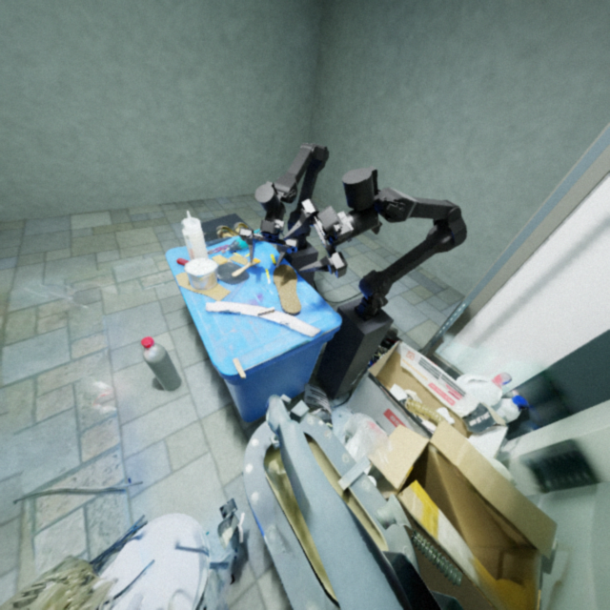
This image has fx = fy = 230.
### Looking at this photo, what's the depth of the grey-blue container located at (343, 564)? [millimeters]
315 millimeters

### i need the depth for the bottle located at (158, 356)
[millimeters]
868 millimeters

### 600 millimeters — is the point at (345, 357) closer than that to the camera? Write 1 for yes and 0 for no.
0

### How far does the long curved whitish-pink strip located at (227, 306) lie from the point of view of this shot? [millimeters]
744 millimeters

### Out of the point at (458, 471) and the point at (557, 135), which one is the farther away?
The point at (557, 135)

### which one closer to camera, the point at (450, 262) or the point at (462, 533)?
The point at (462, 533)

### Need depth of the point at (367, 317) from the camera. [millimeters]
779 millimeters

